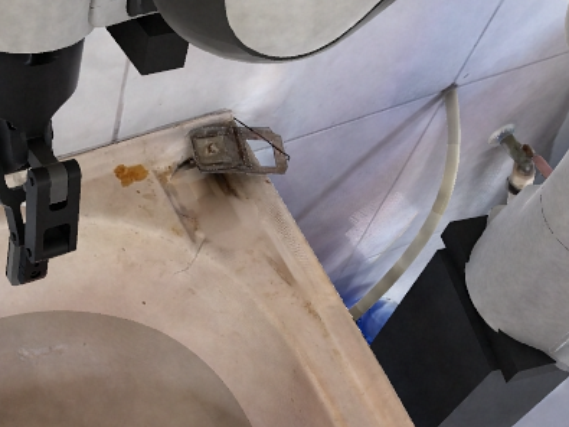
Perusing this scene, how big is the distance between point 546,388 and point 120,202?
51.3 cm

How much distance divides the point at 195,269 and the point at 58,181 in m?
0.516

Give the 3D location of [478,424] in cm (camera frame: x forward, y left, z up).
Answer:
(122.0, -22.3, -24.2)

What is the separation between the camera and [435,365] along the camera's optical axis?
114.5 cm

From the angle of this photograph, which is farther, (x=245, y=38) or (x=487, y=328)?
(x=487, y=328)

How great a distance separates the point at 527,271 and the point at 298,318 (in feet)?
0.718

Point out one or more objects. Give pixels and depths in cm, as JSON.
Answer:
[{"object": "yellow hose", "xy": [356, 313], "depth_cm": 140.8}, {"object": "wall valve", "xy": [514, 182], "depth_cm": 156.7}, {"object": "rusty metal bracket", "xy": [216, 155], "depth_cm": 107.4}]

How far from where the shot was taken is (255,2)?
400mm

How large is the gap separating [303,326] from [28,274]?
45.5cm

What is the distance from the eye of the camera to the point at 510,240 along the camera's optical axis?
1003 mm

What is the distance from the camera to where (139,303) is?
1091mm

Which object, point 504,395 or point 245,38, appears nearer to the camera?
point 245,38

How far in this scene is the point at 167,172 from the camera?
1072 mm

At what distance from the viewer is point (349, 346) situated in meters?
1.012

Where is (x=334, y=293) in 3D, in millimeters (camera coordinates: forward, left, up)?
(1026, -48, -77)

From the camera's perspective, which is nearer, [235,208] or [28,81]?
[28,81]

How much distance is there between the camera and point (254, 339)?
1048 mm

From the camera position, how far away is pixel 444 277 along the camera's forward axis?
109.9 cm
